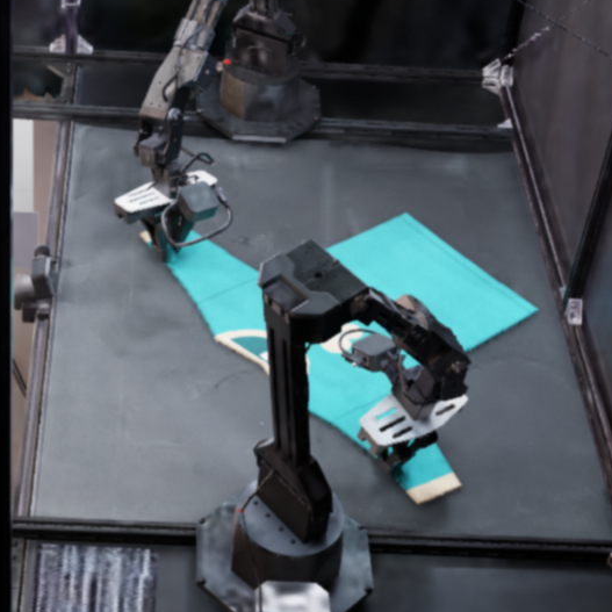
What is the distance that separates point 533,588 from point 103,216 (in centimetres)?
85.0

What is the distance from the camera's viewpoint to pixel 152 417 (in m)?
2.002

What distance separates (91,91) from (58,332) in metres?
0.591

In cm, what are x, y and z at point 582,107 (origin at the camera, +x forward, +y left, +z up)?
(225.2, -40.1, 28.9)

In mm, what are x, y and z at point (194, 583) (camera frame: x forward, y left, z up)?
(1816, 131, -324)

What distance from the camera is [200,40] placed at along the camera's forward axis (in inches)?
83.17

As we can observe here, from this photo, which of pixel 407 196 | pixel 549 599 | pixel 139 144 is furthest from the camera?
pixel 407 196

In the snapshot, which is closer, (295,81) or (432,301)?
(432,301)

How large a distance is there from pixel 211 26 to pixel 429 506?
28.37 inches

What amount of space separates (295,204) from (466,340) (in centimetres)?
36.9

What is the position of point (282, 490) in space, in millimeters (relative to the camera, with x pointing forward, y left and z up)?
(1741, 27, -206)

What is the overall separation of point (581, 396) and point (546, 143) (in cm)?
49.1

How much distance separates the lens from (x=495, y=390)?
6.934ft

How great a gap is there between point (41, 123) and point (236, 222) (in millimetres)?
729

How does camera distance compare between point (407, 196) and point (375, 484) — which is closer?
point (375, 484)

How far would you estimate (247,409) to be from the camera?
6.670 feet

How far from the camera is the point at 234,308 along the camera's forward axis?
216.8 cm

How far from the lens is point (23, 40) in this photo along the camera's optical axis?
2608 mm

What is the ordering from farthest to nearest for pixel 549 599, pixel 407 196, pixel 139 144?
pixel 407 196 > pixel 139 144 > pixel 549 599

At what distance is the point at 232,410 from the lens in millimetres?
2028

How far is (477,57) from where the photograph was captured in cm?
266.4

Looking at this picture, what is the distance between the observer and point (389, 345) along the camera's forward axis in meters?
1.905

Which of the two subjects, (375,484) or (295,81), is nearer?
(375,484)
